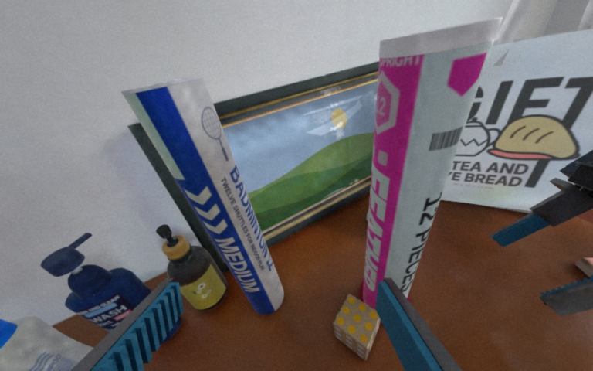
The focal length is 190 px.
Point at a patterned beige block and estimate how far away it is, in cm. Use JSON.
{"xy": [353, 328], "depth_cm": 28.4}
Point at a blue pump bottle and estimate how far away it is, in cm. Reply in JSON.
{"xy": [112, 287], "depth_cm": 27.3}
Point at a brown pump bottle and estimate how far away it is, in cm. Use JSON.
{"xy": [183, 256], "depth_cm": 32.7}
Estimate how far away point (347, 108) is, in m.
0.505
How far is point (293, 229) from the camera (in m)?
0.513
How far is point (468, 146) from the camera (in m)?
0.444
